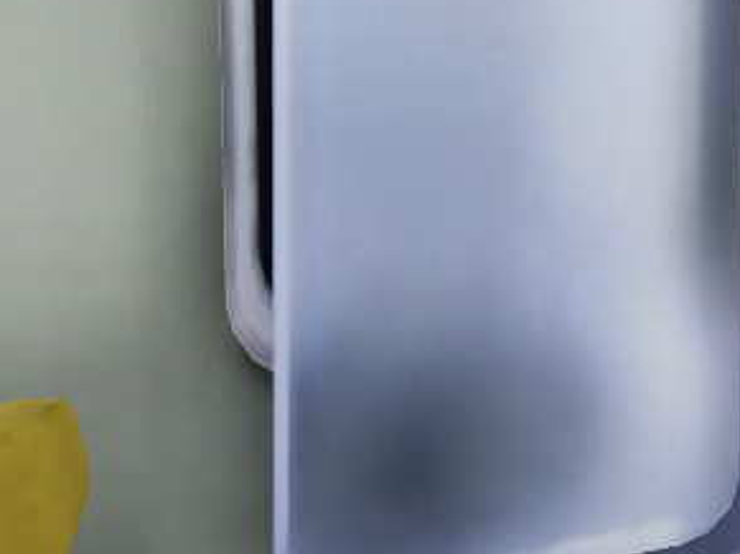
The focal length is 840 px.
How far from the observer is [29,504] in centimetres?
9.4

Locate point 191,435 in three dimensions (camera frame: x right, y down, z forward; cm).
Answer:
(-3.1, 2.8, 15.8)

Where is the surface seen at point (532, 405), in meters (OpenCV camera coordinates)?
(0.024, 0.019, 0.126)

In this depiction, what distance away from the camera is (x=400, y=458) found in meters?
0.131

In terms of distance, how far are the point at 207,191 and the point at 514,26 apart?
62mm

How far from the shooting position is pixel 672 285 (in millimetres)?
118

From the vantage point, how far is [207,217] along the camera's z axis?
14.7cm

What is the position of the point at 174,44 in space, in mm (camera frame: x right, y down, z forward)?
(-32, -39, 140)

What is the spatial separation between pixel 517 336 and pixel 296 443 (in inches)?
1.47

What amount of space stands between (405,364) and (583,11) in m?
0.057

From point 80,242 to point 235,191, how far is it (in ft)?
0.115

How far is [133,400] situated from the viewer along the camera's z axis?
0.518ft

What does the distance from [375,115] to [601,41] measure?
3.3 cm

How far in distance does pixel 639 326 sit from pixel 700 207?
1.9 cm

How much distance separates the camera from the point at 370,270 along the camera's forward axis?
0.123 m

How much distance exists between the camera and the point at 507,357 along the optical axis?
124mm

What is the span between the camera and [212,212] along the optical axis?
147mm

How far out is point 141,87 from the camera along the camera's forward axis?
142 mm
